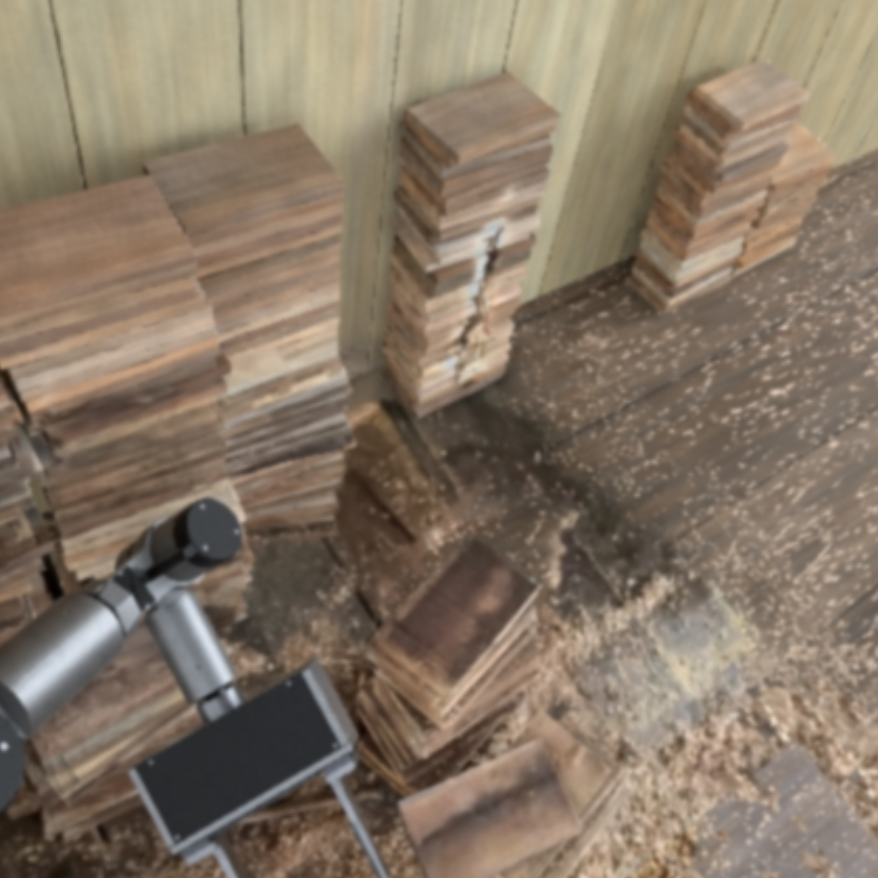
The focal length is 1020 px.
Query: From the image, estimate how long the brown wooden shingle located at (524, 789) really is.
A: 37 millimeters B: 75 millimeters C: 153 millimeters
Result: C
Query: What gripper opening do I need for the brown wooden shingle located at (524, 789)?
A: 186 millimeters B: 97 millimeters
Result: B
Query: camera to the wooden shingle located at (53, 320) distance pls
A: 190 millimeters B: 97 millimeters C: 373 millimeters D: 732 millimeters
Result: D
